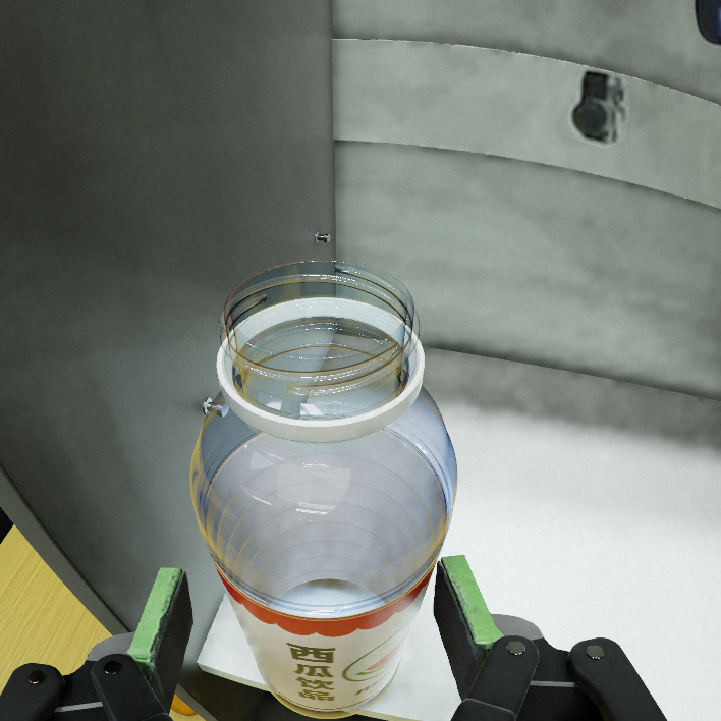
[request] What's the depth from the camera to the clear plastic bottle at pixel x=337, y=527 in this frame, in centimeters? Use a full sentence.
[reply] The estimated depth of the clear plastic bottle at pixel x=337, y=527 from the camera is 9cm.
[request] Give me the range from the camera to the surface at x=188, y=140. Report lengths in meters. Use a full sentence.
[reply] The surface at x=188, y=140 appears at a camera distance of 0.14m.
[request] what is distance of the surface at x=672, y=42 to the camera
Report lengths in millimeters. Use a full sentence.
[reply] The depth of the surface at x=672, y=42 is 230mm.
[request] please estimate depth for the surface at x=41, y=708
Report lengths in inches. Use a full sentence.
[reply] The range from the camera to the surface at x=41, y=708 is 3in.
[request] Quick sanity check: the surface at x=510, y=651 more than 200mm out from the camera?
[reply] no
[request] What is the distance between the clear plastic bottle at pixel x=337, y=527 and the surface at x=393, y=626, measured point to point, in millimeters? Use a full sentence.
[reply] The clear plastic bottle at pixel x=337, y=527 and the surface at x=393, y=626 are 54mm apart.
